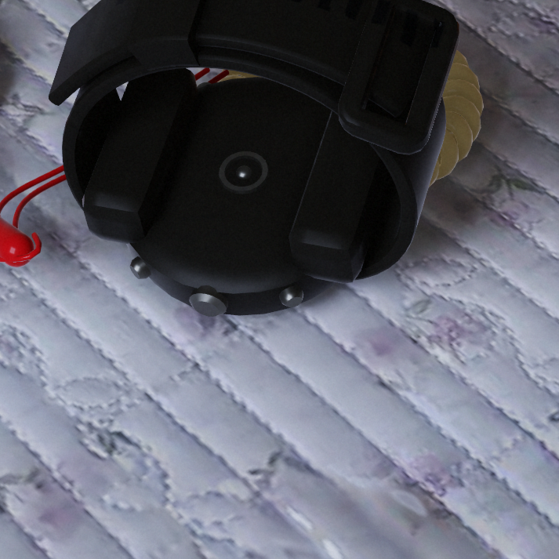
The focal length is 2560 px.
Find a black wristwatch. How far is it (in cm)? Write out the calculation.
Position in the image: (214, 224)
Edge pixels: (52, 82), (427, 189)
Size in the image = √((427 − 52)² + (189 − 82)²) = 390 px
Physical size ≈ 7.0 cm
Distance = focal length × physical size ÷ size in the image = 2560 × 7.0 ÷ 390 = 45.9 cm
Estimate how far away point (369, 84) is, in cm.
43.9
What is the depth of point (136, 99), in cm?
48.3
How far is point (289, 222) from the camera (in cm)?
47.2
